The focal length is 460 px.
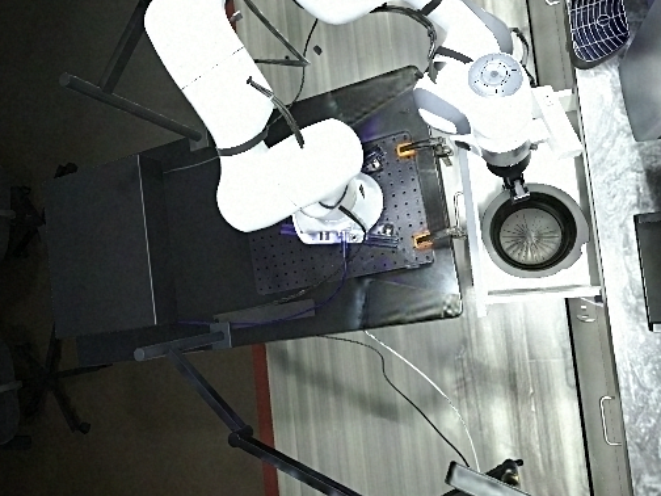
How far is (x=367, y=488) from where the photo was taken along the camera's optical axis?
185.1 centimetres

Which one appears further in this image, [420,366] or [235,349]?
[235,349]

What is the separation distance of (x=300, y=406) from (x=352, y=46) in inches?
60.96

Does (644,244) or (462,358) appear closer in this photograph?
(644,244)

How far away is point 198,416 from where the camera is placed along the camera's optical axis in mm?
2168

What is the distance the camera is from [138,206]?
1.227 metres

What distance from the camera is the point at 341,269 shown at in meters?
1.067

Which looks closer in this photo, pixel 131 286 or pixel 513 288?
pixel 513 288

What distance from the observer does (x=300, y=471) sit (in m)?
0.856

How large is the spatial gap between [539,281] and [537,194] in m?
0.266

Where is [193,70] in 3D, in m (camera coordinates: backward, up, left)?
(-0.615, 0.236, 0.182)

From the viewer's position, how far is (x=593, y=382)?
4.010 feet

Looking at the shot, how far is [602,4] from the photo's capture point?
0.843 meters

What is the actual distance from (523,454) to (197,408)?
1.433m

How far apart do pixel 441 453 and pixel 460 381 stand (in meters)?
0.293

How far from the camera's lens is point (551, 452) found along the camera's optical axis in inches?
63.15

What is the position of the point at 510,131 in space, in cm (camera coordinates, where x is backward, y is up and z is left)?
(-64.9, 16.6, -25.8)

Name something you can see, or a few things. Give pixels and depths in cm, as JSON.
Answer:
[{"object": "round dark container", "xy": [516, 242], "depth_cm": 94.7}]
